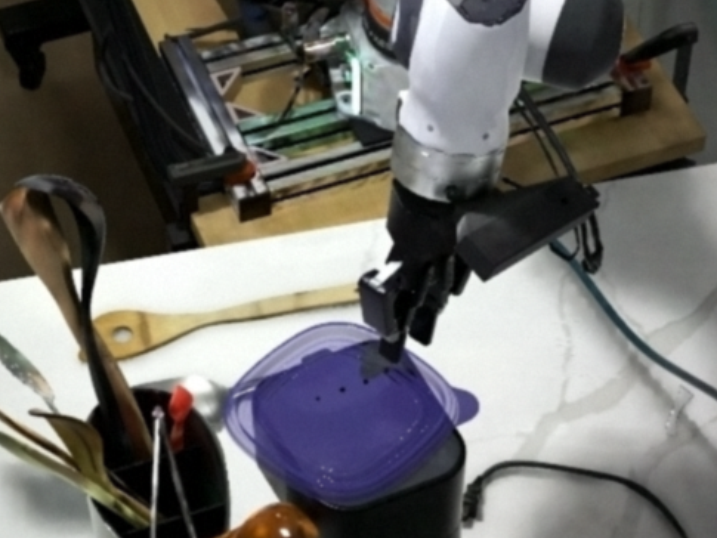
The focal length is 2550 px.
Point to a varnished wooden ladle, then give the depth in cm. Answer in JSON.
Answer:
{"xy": [281, 525], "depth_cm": 205.0}

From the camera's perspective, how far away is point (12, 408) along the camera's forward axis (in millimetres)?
2440

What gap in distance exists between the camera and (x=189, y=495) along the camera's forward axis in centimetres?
229.3

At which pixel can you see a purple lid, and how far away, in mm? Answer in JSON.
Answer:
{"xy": [376, 433], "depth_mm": 2089}

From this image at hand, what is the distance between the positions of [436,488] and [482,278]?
7.79 inches

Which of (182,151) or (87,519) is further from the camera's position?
(182,151)

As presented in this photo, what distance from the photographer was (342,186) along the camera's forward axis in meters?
2.900

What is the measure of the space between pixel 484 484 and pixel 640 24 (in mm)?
1594

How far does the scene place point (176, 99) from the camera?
3002 millimetres

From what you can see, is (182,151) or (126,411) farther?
(182,151)

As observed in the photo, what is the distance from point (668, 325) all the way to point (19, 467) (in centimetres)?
64.9

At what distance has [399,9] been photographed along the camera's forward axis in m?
1.996

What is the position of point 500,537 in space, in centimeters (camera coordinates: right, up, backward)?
(13.0, -24.6, -233.5)

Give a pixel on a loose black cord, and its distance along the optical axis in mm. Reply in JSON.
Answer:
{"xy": [467, 510], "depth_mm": 2335}

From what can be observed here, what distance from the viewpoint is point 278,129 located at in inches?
115.09

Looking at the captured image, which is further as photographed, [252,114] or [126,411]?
[252,114]

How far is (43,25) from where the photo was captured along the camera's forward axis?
3945 millimetres

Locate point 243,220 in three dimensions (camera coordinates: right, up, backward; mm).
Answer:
(-130, 54, -2873)

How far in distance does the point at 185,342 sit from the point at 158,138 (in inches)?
20.38

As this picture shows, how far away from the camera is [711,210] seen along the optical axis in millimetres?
2622
